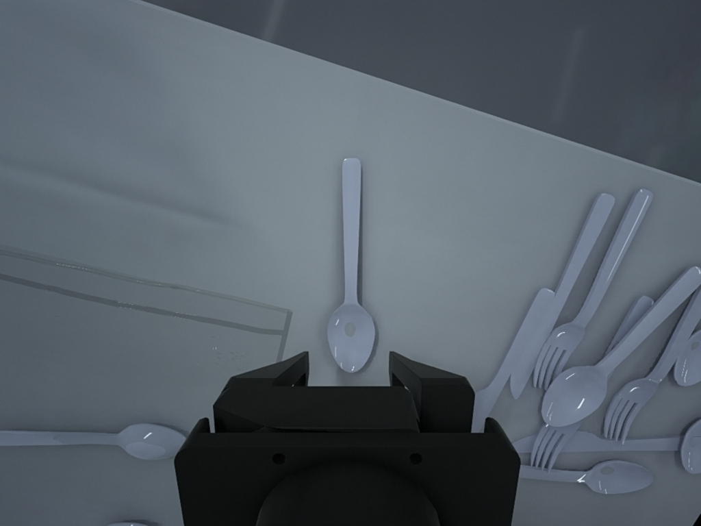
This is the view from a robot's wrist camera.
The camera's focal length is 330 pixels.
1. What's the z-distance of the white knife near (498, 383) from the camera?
10.0 inches
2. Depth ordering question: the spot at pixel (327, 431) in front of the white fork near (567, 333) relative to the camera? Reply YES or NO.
YES
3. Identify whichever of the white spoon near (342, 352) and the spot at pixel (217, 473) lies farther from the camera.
the white spoon near (342, 352)
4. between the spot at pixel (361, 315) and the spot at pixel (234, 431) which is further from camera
the spot at pixel (361, 315)
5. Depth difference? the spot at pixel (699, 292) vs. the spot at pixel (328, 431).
5.0 inches
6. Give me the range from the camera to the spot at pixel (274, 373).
5.4 inches
